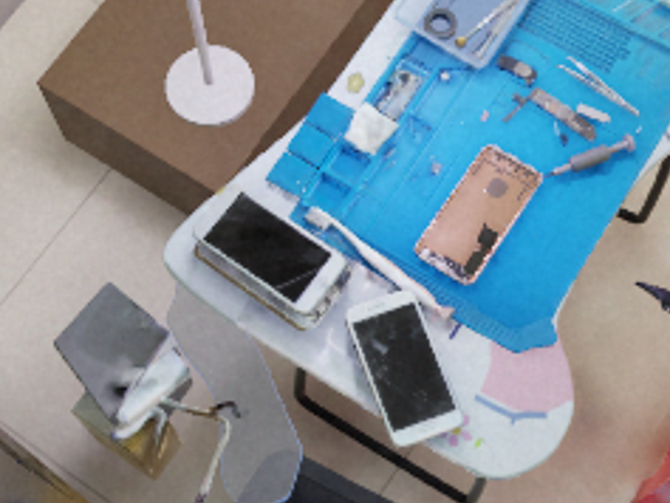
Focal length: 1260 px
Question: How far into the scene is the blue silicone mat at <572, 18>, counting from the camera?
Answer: Looks like 4.8 feet.

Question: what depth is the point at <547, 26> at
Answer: Roughly 4.8 feet.

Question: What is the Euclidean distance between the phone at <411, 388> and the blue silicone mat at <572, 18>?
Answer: About 1.6 feet, straight-line.

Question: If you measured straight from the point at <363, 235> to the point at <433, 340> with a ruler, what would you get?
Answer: That's roughly 0.5 feet.

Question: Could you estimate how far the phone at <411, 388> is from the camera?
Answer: Depth: 4.2 feet.

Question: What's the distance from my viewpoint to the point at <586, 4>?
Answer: 4.8 feet, roughly.

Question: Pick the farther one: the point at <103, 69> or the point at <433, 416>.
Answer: The point at <103, 69>, I'd say.

